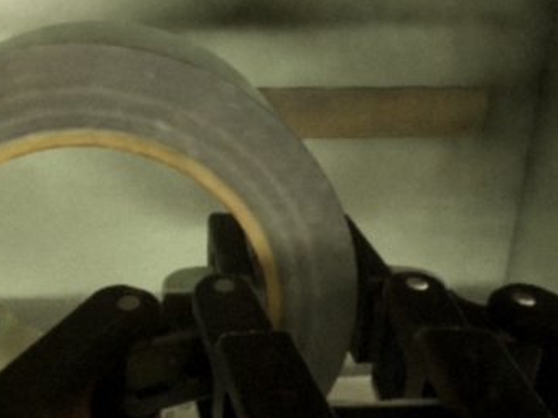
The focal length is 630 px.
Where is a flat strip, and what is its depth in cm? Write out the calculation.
Position in the image: (300, 102)
Endpoints: (373, 87), (373, 137)
Apparent size = 137 − 87 = 50 px
Actual size ≈ 2.5 cm
Depth = focal length × actual size ÷ apparent size = 630 × 2.5 ÷ 50 = 31.5 cm
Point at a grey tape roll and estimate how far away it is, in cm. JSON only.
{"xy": [73, 86], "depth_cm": 11.6}
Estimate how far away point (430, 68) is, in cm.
31.1
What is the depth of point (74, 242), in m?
0.33
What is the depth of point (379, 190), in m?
0.33
